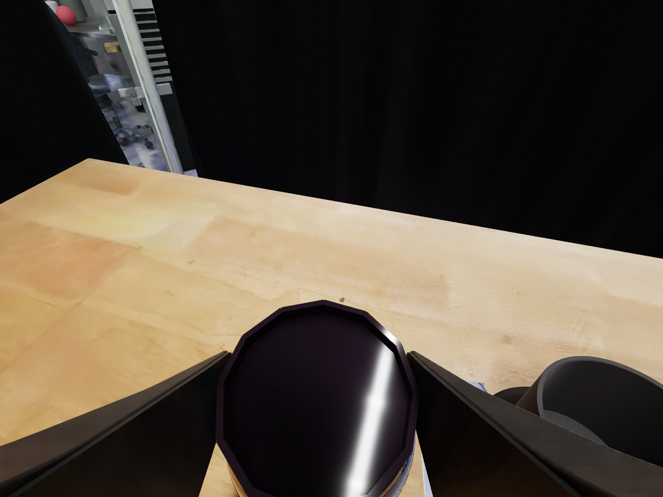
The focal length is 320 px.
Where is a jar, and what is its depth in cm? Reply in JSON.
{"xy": [328, 395], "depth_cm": 9.8}
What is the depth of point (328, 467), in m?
0.086
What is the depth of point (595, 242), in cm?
60.7
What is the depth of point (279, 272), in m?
0.310
